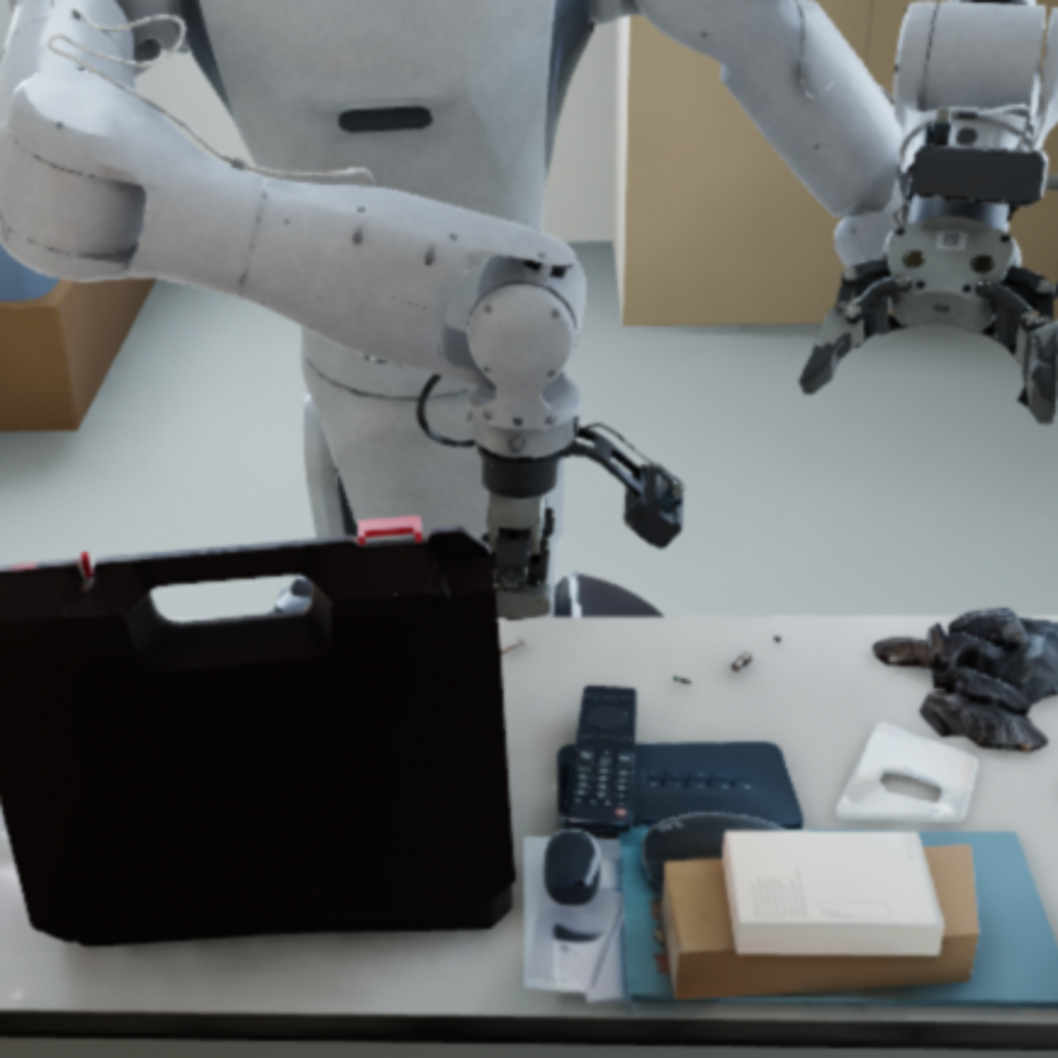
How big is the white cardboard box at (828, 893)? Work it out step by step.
Actual span: about 12.5 cm
Opposite edges: (727, 893), (935, 893)
Span in the image = 935 - 727 = 208 px
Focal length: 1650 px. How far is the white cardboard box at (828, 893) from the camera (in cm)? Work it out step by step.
Distance = focal length * actual span / span in the image = 1650 * 12.5 / 208 = 99.2 cm
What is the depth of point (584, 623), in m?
1.394
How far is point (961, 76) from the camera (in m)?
1.011
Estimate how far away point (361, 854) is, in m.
1.014
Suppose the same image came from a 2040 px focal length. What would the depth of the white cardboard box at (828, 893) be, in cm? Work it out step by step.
Distance = focal length * actual span / span in the image = 2040 * 12.5 / 208 = 122.6 cm
